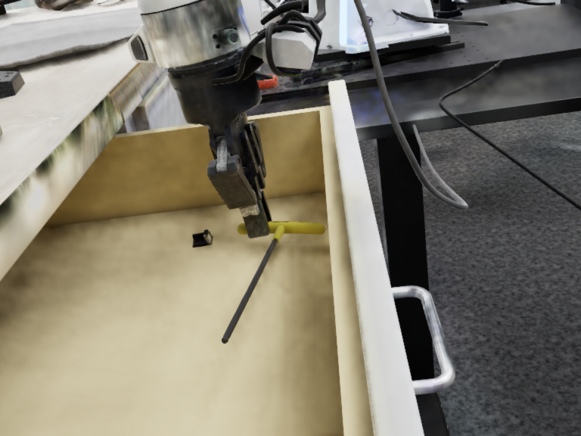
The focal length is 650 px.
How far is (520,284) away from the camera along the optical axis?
1.72 meters

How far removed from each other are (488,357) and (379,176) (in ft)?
2.02

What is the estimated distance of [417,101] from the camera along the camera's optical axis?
0.85m

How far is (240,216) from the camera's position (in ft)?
2.39

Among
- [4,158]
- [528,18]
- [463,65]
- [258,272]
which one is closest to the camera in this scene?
[4,158]

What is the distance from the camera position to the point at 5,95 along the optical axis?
0.69 m

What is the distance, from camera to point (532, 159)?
239.1 centimetres

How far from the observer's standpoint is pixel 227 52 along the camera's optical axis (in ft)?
1.79

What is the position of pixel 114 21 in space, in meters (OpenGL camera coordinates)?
(-0.283, 0.316, -1.052)

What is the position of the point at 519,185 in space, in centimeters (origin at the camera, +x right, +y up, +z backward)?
(78.6, 11.3, -222.7)

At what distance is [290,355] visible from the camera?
497 mm

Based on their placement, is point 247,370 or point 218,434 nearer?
point 218,434

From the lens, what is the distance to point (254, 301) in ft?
1.87

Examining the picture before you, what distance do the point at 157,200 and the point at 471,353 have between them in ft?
3.30

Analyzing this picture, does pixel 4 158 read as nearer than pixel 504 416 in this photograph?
Yes

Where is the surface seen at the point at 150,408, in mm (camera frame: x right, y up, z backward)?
(-100, -136, -468)

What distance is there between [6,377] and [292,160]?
36.7 cm

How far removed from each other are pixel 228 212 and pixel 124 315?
0.659 ft

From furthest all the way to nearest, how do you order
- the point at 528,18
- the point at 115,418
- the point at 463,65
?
1. the point at 528,18
2. the point at 463,65
3. the point at 115,418

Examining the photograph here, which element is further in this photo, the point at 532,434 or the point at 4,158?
the point at 532,434

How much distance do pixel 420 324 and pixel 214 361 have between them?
81.1cm

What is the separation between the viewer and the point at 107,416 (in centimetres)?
46.7

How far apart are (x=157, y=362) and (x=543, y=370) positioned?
115.2 centimetres
